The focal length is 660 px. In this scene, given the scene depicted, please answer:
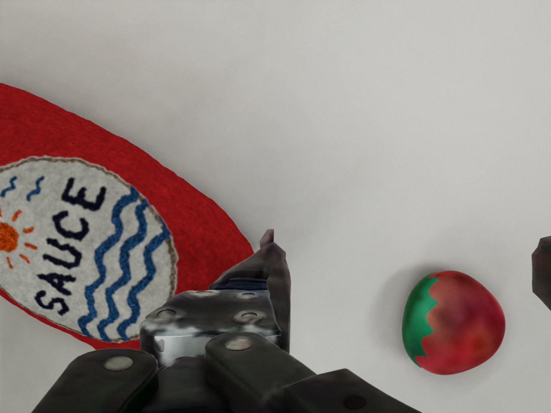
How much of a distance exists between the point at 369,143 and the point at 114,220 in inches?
4.83

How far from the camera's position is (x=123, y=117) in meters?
0.292

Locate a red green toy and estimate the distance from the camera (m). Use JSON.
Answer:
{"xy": [468, 328], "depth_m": 0.273}

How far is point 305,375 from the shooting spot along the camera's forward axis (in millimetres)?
93

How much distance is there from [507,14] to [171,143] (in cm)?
15.6

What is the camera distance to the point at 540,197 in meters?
0.299

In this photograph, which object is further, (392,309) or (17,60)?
(392,309)

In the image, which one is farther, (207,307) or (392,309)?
(392,309)

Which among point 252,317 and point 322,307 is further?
point 322,307

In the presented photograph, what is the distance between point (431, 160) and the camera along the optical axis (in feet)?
0.969

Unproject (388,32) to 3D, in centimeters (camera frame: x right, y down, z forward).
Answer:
(4.9, -7.5, 28.2)

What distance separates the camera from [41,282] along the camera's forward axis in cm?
23.3

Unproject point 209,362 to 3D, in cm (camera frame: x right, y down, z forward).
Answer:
(-1.0, 2.4, 10.1)

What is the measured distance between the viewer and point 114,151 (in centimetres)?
24.4

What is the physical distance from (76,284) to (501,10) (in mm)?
206

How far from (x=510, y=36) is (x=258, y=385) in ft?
0.782

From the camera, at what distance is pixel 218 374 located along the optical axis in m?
0.099

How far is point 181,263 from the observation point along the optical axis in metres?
0.231
